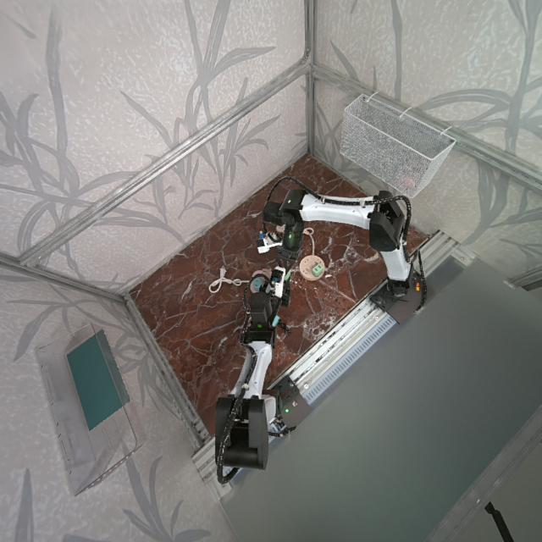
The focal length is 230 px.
distance from the beige round power strip at pixel [304, 270] to the white mesh basket at pixel [425, 179] (metres)	0.498
the beige round power strip at pixel [304, 270] depth (from camera) (metres)	0.942
lens-to-point [246, 367] distance (metres)	0.530
less depth (the white mesh basket at pixel [425, 179] vs the clear bin at pixel [97, 462])	clear bin
depth of point [196, 247] (metres)	1.094
viewer distance to point [394, 233] (metres)	0.557
the clear bin at pixel [97, 462] → point [246, 367] length (metres)	0.380
point [235, 429] vs point [210, 423] farther	point [210, 423]
